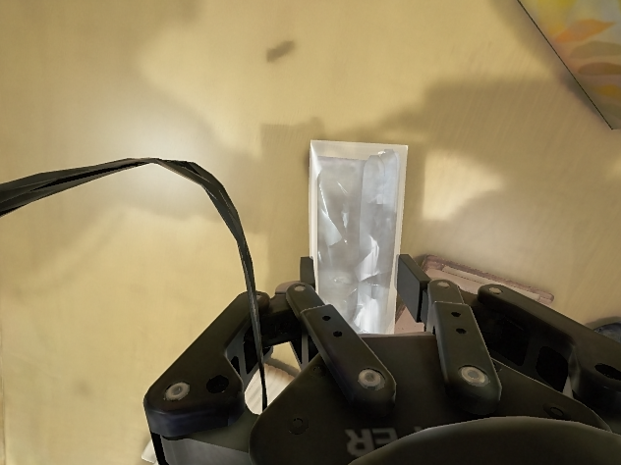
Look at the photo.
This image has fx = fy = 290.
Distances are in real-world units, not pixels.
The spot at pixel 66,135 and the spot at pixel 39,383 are 22 cm apart.
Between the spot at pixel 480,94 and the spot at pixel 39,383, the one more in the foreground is the spot at pixel 480,94.
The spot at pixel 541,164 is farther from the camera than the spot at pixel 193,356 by 12 cm.
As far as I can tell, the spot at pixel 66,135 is 20 cm from the camera.
